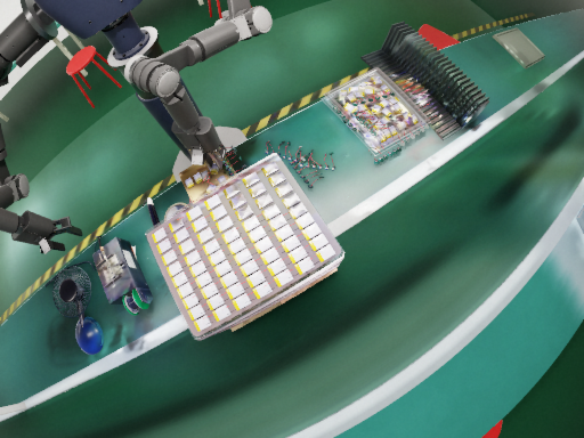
Estimate the true distance between the black slotted rack at (x=421, y=72) and the packed batteries at (x=310, y=229).
[a] 50.8 inches
[b] 29.2 inches
[c] 88.3 inches
[d] 16.8 inches
[b] 29.2 inches
Estimate the true distance between point (x=119, y=216) and point (x=108, y=394).
[a] 48.5 inches
[b] 189.1 inches
[c] 24.6 inches
[d] 95.8 inches
[a] 48.5 inches
Estimate the true distance between point (x=411, y=135) and point (x=240, y=379).
[a] 61.6 inches
[b] 17.8 inches
[c] 33.1 inches
[c] 33.1 inches
Estimate the true distance between point (x=331, y=180) and point (x=329, y=424).
[a] 26.4 inches
[b] 17.8 inches
[a] 26.4 inches
